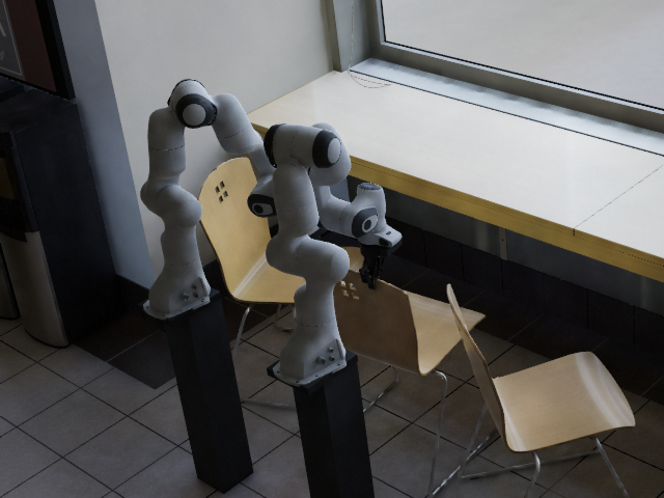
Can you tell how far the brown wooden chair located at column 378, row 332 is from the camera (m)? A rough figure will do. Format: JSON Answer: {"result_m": 4.2}
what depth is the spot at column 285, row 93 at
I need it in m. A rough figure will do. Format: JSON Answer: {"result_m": 5.6}
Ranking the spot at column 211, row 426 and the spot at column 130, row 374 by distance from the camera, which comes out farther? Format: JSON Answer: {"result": "spot at column 130, row 374"}
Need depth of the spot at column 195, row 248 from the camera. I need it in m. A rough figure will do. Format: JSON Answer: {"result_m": 4.2}
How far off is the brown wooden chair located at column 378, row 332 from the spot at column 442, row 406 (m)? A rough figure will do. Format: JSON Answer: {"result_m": 0.3}
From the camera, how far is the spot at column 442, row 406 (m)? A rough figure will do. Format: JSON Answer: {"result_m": 4.3}
